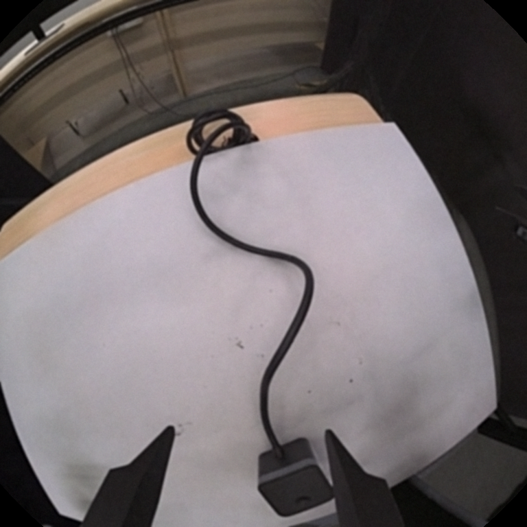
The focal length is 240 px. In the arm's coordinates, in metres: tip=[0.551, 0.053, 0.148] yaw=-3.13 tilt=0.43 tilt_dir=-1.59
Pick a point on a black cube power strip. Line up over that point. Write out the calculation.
Black cube power strip: pixel (278, 479)
Spot straight below the gripper: (255, 365)
Offset right in the picture ≈ 0.021 m
Offset up in the picture ≈ -0.100 m
Picture right, in the arm's axes = (cos(yaw), sin(yaw)) = (cos(-3.13), sin(-3.13)) = (-1.000, -0.012)
Picture up, in the arm's axes = (-sin(yaw), cos(yaw)) = (0.012, -1.000)
Move = offset right · picture right + offset up · picture up = 0.021 · (-1.000, -0.012) + (-0.100) · (0.012, -1.000) = (-0.022, 0.100) m
New position = tip + move = (0.551, 0.053) + (-0.022, 0.100) = (0.529, 0.153) m
Length of the move = √((-0.022)² + 0.100²) = 0.102 m
Already lined up (within 0.02 m)? 0.102 ≥ 0.02, so no
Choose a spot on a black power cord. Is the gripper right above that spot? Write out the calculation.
Black power cord: pixel (195, 170)
Spot straight below the gripper: (255, 365)
Offset right in the picture ≈ -0.055 m
Offset up in the picture ≈ 0.179 m
Picture right, in the arm's axes = (cos(yaw), sin(yaw)) = (cos(-3.13), sin(-3.13)) = (-1.000, -0.012)
Picture up, in the arm's axes = (-sin(yaw), cos(yaw)) = (0.012, -1.000)
Move = offset right · picture right + offset up · picture up = -0.055 · (-1.000, -0.012) + 0.179 · (0.012, -1.000) = (0.057, -0.178) m
New position = tip + move = (0.551, 0.053) + (0.057, -0.178) = (0.608, -0.125) m
Length of the move = √(0.057² + (-0.178)²) = 0.187 m
Lined up (within 0.02 m)? 0.187 ≥ 0.02, so no
